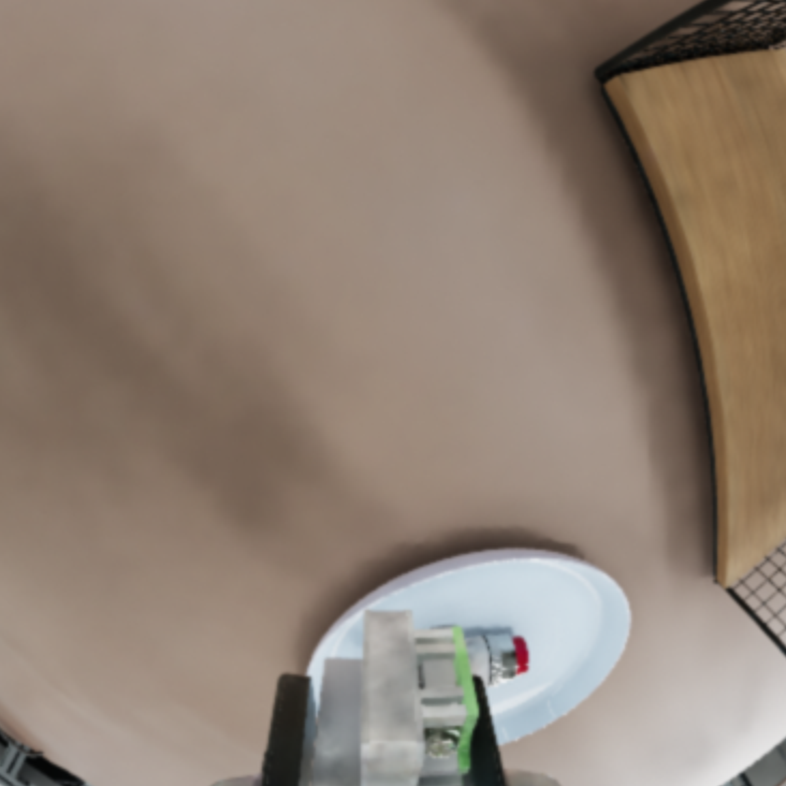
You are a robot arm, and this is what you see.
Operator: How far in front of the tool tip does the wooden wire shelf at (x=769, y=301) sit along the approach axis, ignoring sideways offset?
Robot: about 8.4 cm
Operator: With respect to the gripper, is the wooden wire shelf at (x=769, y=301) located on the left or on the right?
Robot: right
